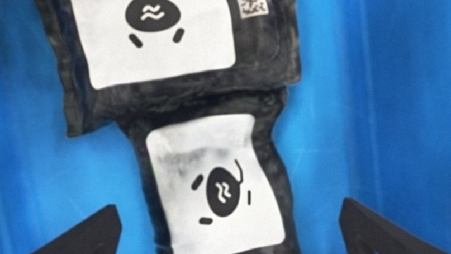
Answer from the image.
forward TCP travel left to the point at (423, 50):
3.0 cm.
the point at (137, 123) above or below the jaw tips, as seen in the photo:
Above.
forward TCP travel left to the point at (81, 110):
3.8 cm.
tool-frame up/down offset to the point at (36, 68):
Up by 4.4 cm.
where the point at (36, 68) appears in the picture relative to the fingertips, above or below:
Above.
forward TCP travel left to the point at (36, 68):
6.1 cm.
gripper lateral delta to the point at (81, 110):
Left by 7.1 cm.
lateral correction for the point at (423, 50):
Right.
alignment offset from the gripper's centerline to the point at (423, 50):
Right by 8.1 cm / up by 5.9 cm.
